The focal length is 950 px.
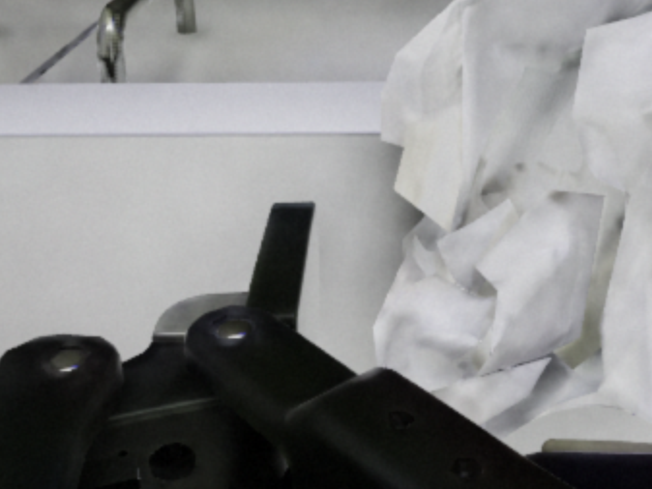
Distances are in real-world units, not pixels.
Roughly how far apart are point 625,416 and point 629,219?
3.36 inches

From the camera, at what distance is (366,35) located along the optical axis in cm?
36.5

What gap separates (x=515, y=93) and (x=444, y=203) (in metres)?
0.03

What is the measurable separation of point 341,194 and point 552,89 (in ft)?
0.15

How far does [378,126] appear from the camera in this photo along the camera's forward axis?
0.19 metres

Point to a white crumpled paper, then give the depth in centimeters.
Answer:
(552, 227), 15.0 centimeters

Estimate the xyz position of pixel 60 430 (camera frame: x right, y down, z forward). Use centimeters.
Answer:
(-2.7, 1.9, 9.8)

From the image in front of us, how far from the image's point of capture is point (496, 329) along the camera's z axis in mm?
151

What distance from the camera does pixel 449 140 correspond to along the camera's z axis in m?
0.15

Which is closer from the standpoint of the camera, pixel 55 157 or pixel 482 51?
pixel 482 51

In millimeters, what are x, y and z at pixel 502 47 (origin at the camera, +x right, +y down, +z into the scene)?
(31, -35, 167)

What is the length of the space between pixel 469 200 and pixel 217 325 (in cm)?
8.0

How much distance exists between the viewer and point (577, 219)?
148mm

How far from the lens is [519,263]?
15.2 centimetres

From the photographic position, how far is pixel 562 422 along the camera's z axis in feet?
0.71

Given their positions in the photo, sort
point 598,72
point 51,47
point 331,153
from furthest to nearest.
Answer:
1. point 51,47
2. point 331,153
3. point 598,72

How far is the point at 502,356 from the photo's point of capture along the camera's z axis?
0.516 ft

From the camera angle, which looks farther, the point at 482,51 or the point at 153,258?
the point at 153,258
